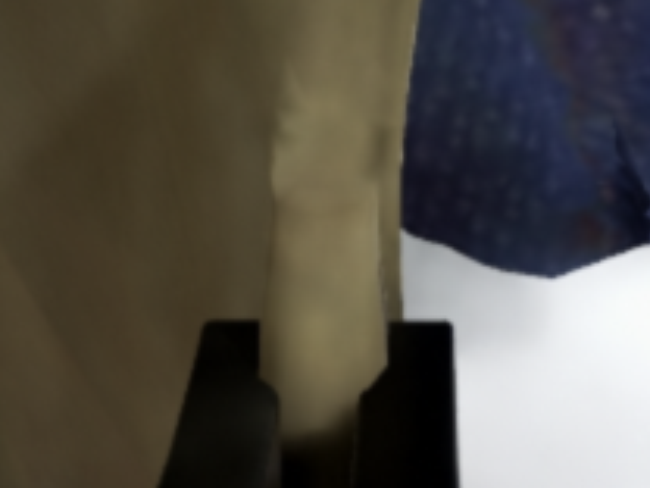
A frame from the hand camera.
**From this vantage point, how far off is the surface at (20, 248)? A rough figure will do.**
around 22 cm

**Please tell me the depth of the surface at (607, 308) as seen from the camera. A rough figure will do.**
around 26 cm

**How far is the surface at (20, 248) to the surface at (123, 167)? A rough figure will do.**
around 4 cm

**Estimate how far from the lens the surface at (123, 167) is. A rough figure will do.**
around 18 cm

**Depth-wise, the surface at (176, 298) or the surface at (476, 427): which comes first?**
the surface at (176, 298)

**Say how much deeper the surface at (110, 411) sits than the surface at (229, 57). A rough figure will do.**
around 7 cm

